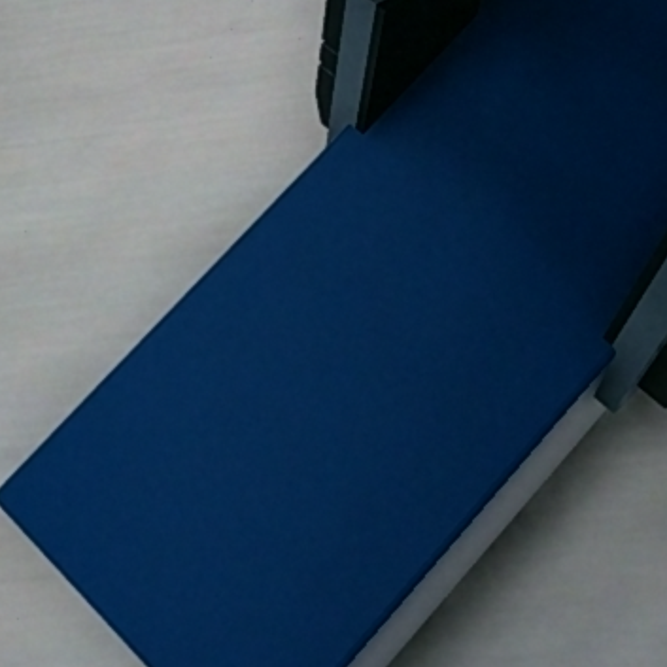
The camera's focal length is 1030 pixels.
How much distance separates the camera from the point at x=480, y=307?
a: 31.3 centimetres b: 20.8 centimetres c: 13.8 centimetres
c: 13.8 centimetres
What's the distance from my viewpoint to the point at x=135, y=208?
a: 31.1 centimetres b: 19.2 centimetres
b: 19.2 centimetres
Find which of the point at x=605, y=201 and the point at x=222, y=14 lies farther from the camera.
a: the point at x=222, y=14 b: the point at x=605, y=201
a: the point at x=222, y=14
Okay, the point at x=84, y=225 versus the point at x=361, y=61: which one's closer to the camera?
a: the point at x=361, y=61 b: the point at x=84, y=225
a: the point at x=361, y=61
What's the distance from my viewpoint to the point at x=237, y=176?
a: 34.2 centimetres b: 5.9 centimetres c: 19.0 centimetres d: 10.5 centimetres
c: 19.0 centimetres
